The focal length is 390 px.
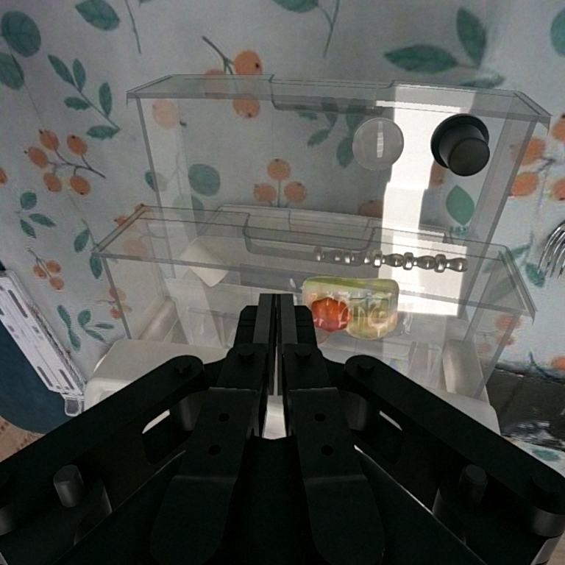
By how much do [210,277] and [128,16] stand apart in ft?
0.720

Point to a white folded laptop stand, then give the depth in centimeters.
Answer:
[27,333], 54.9 centimeters

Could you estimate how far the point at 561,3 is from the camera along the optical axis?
238mm

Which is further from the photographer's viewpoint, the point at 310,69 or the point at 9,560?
the point at 310,69

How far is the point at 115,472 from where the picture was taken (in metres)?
0.096

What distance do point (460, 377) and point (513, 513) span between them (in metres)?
0.151

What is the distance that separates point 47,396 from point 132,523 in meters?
0.730

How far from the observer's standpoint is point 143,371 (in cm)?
20.9

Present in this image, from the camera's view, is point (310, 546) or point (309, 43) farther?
point (309, 43)

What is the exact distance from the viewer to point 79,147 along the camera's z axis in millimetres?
371

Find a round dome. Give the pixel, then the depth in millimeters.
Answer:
(371, 148), 235 millimeters

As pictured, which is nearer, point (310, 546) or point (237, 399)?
point (310, 546)

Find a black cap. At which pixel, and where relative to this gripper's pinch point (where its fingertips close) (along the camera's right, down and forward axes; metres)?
(462, 140), offset (0.096, -0.090, 0.047)

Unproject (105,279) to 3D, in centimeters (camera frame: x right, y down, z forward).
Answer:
(-21.3, -0.3, 47.1)

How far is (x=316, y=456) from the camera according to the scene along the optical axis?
8.0 centimetres

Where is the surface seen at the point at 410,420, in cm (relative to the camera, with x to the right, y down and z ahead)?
(3.2, 3.4, 9.6)

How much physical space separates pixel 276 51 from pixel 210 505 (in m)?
0.303

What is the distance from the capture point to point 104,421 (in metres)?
0.095

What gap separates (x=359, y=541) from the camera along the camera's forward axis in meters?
0.063

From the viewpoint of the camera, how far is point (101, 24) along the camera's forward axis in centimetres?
30.2
